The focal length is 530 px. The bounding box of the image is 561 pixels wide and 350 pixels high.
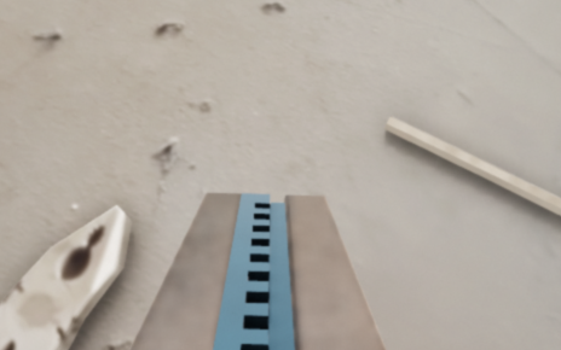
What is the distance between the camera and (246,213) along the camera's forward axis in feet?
0.22

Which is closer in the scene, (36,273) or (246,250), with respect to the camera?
(246,250)

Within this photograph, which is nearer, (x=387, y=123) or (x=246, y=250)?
(x=246, y=250)

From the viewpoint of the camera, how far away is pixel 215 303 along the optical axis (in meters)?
0.04

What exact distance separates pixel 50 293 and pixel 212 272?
7.18 inches

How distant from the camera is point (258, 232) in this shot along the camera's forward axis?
6.0cm

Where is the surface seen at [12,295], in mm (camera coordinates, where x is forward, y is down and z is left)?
(207, 48, 106)

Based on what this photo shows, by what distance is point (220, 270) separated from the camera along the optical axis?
0.166 feet

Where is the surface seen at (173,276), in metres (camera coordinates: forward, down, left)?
(0.049, 0.010, 0.010)

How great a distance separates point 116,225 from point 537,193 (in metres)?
0.18

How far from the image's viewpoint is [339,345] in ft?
0.13

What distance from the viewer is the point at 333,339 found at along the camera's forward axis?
4.0 cm

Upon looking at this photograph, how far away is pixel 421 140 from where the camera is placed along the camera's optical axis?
23.6 cm

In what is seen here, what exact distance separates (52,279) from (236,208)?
0.17m

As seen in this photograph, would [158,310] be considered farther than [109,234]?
No

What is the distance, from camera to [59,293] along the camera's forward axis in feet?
0.68

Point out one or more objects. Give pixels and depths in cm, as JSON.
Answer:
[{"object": "pink handled pliers", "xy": [63, 272], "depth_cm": 21.0}]
